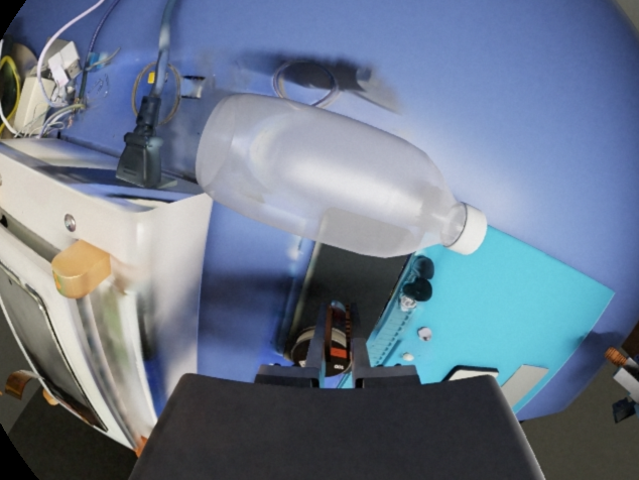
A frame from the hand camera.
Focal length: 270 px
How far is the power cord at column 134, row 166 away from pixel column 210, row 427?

122 millimeters.

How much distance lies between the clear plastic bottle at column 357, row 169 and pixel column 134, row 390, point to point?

198 millimeters.

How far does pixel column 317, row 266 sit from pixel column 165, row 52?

169 millimeters.

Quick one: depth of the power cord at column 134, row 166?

113 millimeters.

